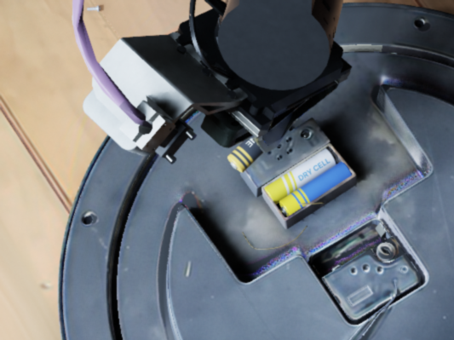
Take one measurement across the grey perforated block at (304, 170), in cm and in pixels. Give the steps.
True span ~ 5.7 cm
Edge pixels: (265, 201), (334, 148)
Span in the image = sqrt((334 - 265)**2 + (201 - 148)**2) = 87 px
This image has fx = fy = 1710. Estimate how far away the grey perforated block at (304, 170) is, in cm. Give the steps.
Distance from the camera = focal length * true span / span in the image = 1710 * 5.7 / 87 = 112.0 cm
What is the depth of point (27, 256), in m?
1.14
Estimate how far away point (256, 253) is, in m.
1.10
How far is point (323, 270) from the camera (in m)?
1.09
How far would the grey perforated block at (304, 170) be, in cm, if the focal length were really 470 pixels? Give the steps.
Distance from the camera = focal length * true span / span in the image = 470 * 5.7 / 87 = 30.8 cm
